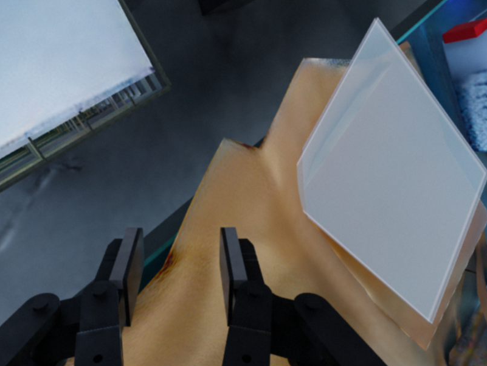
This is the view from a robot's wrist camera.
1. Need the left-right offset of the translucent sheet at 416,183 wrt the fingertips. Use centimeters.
Right 20.3 centimeters
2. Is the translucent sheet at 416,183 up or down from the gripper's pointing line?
Down
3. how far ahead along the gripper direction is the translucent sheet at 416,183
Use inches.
6.0 inches
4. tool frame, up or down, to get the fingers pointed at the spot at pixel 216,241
Down
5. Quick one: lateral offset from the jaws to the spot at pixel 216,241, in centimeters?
Right 1.8 centimeters
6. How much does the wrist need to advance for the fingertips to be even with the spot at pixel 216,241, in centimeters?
3.3 centimeters
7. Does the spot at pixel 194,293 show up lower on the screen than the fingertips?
Yes
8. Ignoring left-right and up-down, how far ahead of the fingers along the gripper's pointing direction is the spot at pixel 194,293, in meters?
0.019 meters
